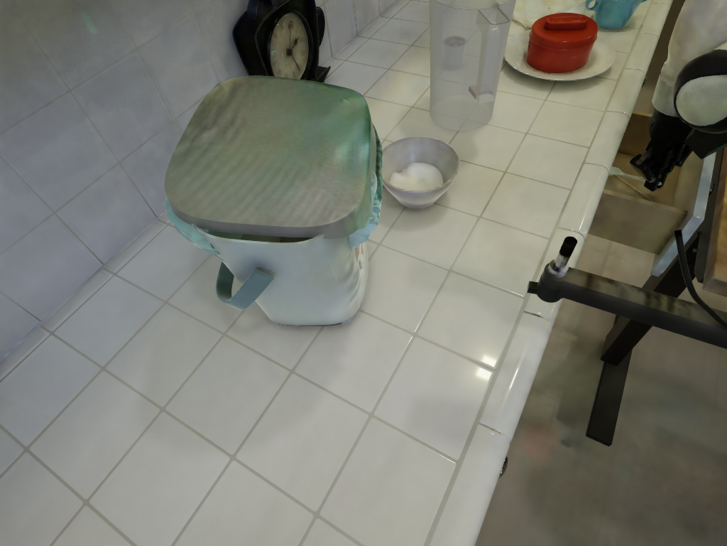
Input: Which is closest to the camera between the green-lidded container at (264, 171) and the bowl at (422, 170)?
Output: The green-lidded container.
Input: Please tell me whether the translucent plastic pitcher at (477, 51) or the white plate at (517, 57) is farther from the camera.
Output: The white plate.
Input: What's the camera's distance to the spot at (105, 127)?
Output: Approx. 58.1 cm.
Input: Need to know the nearer one: the spot at (412, 60) or the red lidded container at (556, 32).
Output: The red lidded container at (556, 32).
Input: Which is further off, the spot at (578, 328) or the spot at (162, 354)?
Output: The spot at (578, 328).
Input: hey which is further back, the spot at (445, 214) or the spot at (164, 469)
Output: The spot at (445, 214).
